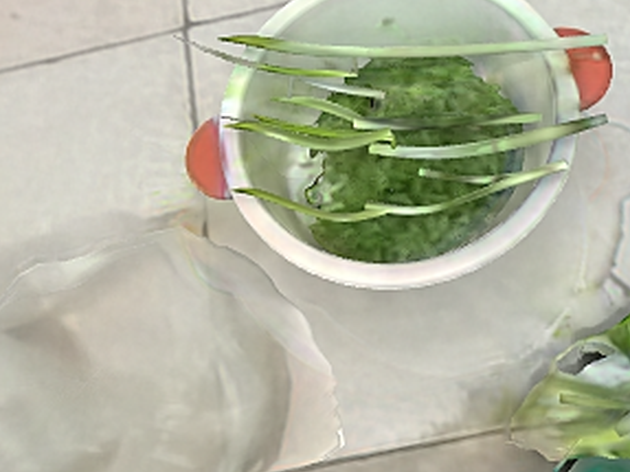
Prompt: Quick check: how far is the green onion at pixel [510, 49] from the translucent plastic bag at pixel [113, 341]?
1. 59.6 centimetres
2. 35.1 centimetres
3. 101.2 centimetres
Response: 2.

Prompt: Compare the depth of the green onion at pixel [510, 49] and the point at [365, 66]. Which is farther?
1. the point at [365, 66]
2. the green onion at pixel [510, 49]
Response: 1.

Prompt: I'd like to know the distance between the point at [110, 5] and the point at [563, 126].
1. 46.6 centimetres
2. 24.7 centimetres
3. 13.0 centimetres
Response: 1.

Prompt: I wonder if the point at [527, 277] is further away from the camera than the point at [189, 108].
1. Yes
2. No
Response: 2.

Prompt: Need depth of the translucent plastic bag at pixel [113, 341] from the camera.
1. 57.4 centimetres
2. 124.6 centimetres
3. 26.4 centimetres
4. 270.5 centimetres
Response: 1.

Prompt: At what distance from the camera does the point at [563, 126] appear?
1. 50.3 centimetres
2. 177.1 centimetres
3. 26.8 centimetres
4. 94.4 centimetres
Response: 1.

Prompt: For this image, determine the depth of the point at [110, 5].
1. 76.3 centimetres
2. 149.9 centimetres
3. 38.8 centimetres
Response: 1.

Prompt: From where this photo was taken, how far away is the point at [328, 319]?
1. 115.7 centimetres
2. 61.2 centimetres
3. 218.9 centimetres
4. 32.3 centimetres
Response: 2.

